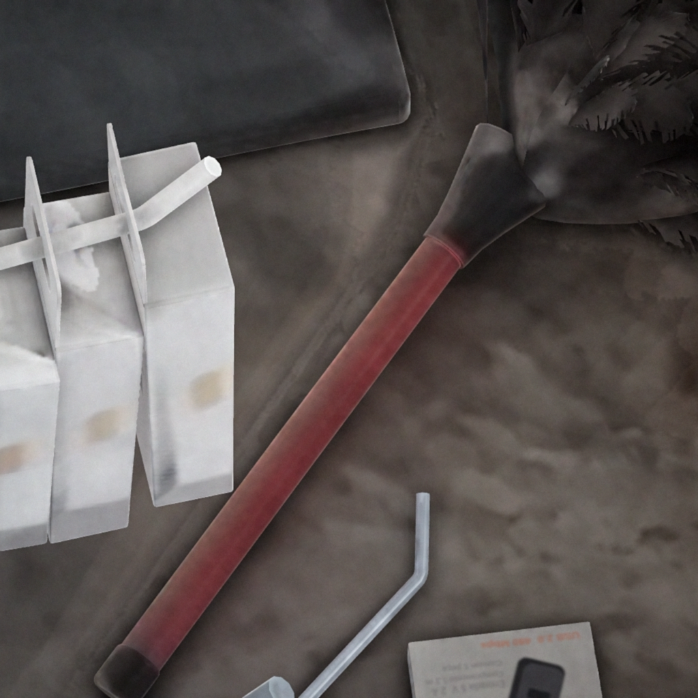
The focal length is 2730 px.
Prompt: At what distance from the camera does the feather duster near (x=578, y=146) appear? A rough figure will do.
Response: around 0.90 meters

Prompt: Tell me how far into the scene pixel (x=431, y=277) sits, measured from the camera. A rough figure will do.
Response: around 0.92 meters

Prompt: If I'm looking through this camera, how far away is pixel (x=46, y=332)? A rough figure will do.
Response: around 0.55 meters

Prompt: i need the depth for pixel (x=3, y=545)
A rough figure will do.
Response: around 0.62 meters

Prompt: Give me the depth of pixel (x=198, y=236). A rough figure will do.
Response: around 0.55 meters

